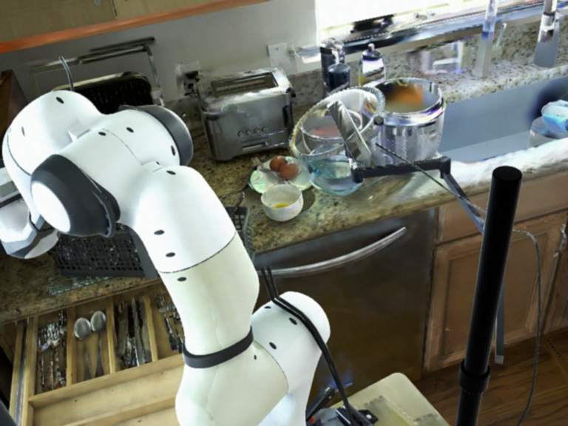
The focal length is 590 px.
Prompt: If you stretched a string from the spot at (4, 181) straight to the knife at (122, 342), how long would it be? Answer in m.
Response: 0.52m.

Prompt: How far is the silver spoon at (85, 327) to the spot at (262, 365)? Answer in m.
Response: 0.83m.

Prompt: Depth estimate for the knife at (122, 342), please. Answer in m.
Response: 1.38m.

